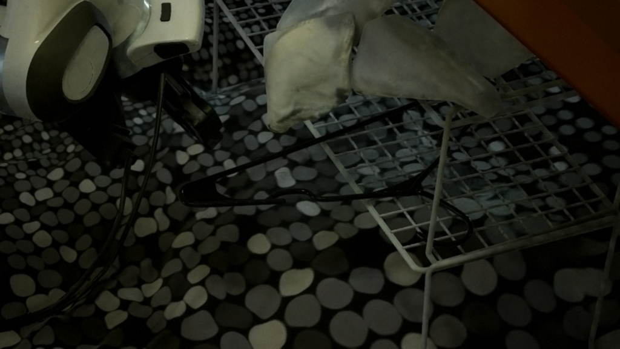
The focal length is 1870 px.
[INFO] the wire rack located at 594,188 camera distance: 6.6ft
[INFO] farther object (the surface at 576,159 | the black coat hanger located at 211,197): the surface at 576,159
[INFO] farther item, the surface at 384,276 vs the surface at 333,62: the surface at 384,276
